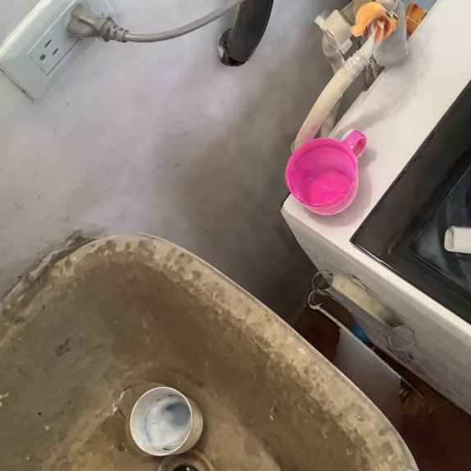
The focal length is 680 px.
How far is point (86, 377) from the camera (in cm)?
86.7
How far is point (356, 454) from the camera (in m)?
0.677
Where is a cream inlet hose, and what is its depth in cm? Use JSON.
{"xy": [342, 74], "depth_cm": 70.3}
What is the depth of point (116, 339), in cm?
86.5
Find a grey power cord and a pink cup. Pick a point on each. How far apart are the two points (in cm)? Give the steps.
Grey power cord: at (100, 29), depth ≈ 63.5 cm
Pink cup: at (310, 173), depth ≈ 79.0 cm
Gap across the image ≈ 24.4 cm
Depth gap = 79.0 − 63.5 = 15.5 cm
Straight-line distance = √(gap across the image² + depth gap²) = √(24.4² + 15.5²) = 28.9 cm
